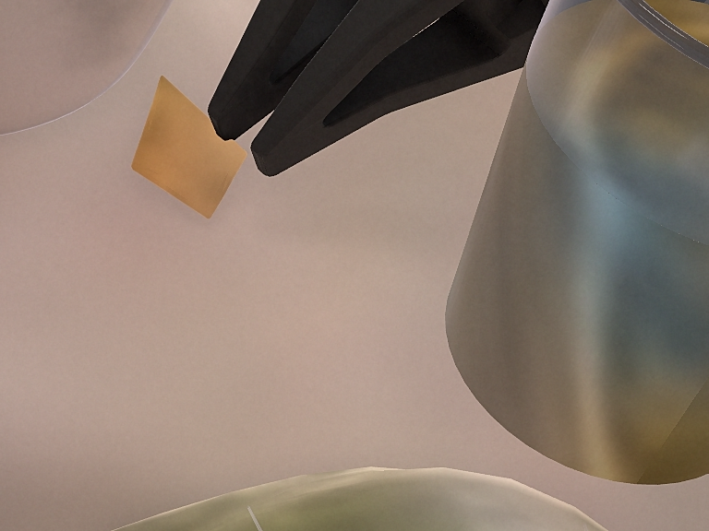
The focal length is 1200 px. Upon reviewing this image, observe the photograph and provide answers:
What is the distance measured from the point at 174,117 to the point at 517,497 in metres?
0.12

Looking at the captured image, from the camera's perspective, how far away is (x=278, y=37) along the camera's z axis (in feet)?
0.78

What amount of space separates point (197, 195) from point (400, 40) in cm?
5.1

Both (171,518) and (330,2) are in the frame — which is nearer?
(171,518)

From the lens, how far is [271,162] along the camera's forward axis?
0.796 ft

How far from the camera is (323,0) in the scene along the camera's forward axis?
0.878 ft

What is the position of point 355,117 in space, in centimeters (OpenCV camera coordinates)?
(0.0, -3.1, 25.4)

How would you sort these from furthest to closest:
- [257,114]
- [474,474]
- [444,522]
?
[257,114], [474,474], [444,522]

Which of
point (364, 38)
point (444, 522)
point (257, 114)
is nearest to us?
point (444, 522)

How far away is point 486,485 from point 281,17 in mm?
104

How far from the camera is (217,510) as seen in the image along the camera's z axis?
0.589ft

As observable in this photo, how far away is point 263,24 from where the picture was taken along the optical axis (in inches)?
9.32

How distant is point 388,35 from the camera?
23.1cm

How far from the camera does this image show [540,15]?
26.3cm

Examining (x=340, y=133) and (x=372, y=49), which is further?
(x=340, y=133)

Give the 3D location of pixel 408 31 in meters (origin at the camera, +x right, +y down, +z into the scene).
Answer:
(0.011, -0.046, 0.234)

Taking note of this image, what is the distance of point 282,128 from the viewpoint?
0.773 feet

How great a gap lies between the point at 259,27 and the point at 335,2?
0.04m

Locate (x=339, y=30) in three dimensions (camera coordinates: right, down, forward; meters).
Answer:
(-0.003, -0.045, 0.232)

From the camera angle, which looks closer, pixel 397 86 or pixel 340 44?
pixel 340 44

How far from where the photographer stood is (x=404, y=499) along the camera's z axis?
0.17 metres

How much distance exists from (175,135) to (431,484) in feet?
0.34
